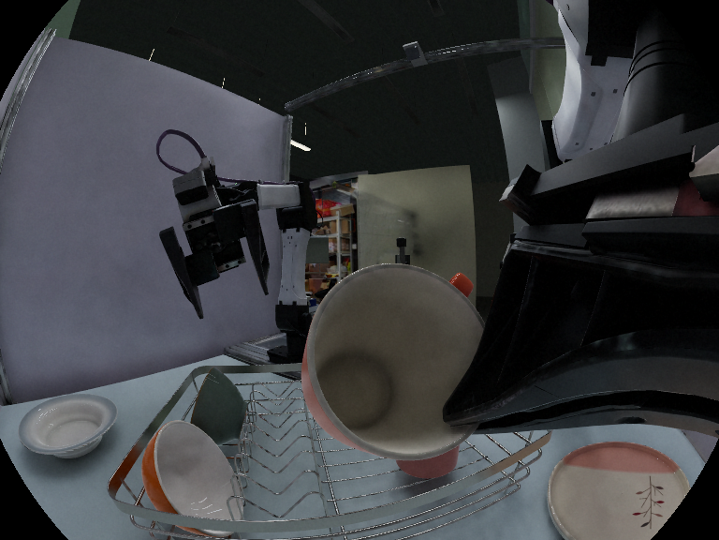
The orange mug at pixel <389, 375> is it farther from camera than the spot at <488, 325>?
A) No
B) Yes
B
The spot at <173, 499> is it farther from camera than the spot at <525, 210>?
A) Yes
B) No
A
The silver wire dish rack at pixel <391, 509> is it farther from camera than the spot at <565, 491>?
A) Yes
B) No
B
The spot at <606, 133> is it farther from camera than the spot at <468, 46>?
A) Yes
B) No
B
Please report the distance between the lens and the spot at <256, 218>.
A) 34.1 cm
B) 88.2 cm
C) 141.9 cm
D) 54.8 cm
A
Could you work out the distance between the silver wire dish rack at pixel <391, 509> and the spot at <488, 325>?
A) 14.6 cm
B) 7.1 cm
C) 20.9 cm
D) 10.2 cm
A
Please determine how far apart the spot at <173, 499> and the orange mug at pixel <389, 375> are.
A) 12.8 cm
B) 24.5 cm
C) 47.2 cm
D) 90.8 cm
B
